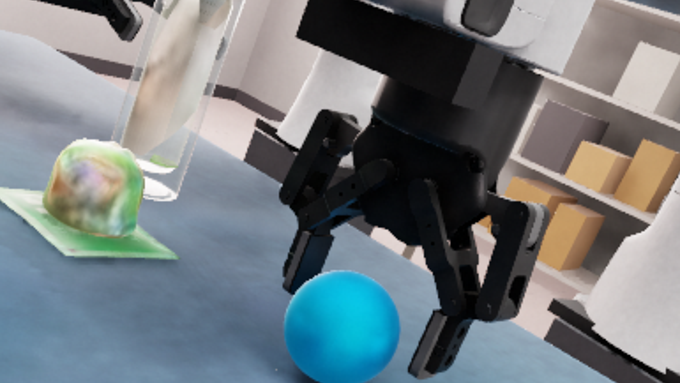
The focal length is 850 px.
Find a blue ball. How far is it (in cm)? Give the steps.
Position in the image: (348, 345)
Opposite edges: (284, 328), (400, 328)
Size in the image = 400 - 284 = 116 px
True size: about 6.2 cm
Distance = focal length * true size / size in the image = 850 * 6.2 / 116 = 45.4 cm
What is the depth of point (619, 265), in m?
0.793
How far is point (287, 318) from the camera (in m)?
0.457
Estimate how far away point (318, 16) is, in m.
0.383
